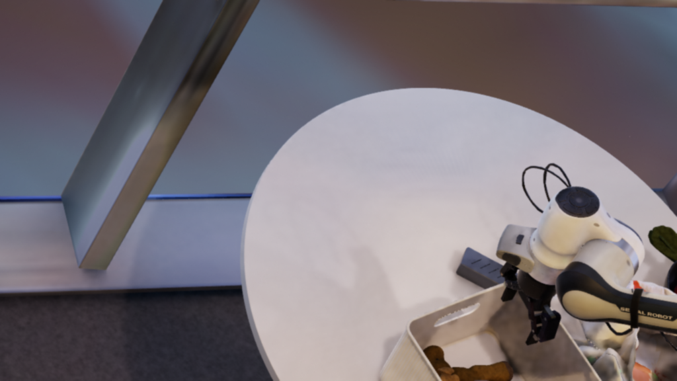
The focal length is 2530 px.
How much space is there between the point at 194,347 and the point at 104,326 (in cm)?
19.4

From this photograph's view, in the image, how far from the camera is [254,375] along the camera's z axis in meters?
5.258

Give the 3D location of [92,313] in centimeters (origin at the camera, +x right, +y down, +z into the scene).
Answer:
(-50.6, 25.2, 519.1)

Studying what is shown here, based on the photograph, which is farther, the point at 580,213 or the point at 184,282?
the point at 184,282

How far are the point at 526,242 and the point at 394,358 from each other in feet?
1.127

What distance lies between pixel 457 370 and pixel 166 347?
97.1cm

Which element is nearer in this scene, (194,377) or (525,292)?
(525,292)

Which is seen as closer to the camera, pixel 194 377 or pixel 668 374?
pixel 668 374

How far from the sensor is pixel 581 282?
4.020 m

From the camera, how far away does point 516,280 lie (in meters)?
4.327

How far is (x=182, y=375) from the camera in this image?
518.8 cm

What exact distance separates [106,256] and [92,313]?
0.122m

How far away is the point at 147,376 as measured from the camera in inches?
202.87

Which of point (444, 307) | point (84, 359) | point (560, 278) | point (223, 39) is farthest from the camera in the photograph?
point (84, 359)

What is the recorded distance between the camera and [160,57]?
15.817 ft

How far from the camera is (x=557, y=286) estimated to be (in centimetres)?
406.2

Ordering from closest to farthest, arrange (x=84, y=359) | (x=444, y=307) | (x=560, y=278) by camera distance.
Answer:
(x=560, y=278)
(x=444, y=307)
(x=84, y=359)

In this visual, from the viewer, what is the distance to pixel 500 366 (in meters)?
4.467

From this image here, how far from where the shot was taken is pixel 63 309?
5.168 meters

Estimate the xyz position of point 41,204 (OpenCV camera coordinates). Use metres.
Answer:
(-0.620, 0.028, 5.273)

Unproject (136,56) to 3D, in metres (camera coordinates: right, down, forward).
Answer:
(-0.394, -0.261, 4.930)

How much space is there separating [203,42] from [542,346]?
0.837 m

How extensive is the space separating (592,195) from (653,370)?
2.227ft
